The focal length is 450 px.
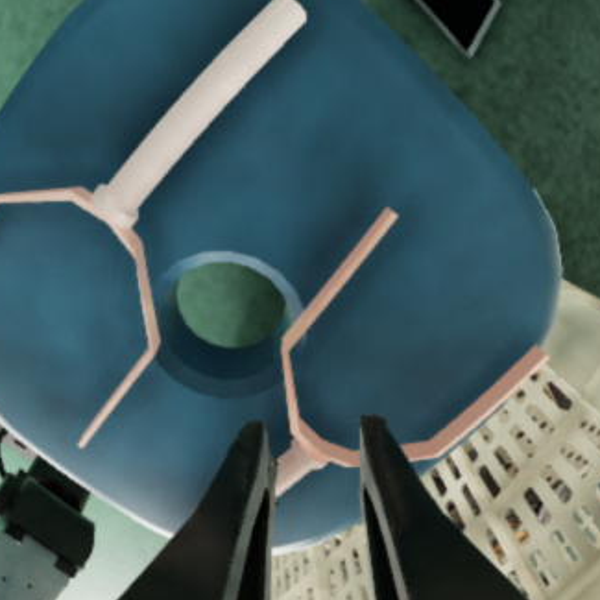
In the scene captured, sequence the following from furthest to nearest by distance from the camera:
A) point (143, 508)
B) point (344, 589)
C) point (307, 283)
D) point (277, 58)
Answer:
1. point (344, 589)
2. point (143, 508)
3. point (307, 283)
4. point (277, 58)

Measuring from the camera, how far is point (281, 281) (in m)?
0.116

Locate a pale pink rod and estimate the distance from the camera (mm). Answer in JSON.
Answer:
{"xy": [266, 24], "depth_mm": 80}

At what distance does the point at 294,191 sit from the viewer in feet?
0.343

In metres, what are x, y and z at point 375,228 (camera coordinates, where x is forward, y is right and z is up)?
(0.102, 0.017, 0.016)

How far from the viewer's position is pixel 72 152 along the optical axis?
0.096m

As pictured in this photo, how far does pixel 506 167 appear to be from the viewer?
105 mm

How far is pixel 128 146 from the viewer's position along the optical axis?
98 millimetres

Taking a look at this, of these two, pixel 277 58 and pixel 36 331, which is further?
pixel 36 331

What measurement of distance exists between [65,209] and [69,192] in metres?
0.014

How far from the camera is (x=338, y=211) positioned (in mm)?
107

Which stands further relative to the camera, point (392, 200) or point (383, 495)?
point (392, 200)

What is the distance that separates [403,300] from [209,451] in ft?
0.242

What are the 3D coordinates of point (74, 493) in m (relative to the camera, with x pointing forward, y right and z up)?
(0.342, -0.194, -0.178)

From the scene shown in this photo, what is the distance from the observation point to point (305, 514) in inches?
5.67

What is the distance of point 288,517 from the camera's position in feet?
0.474

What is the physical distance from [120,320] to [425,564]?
95 mm
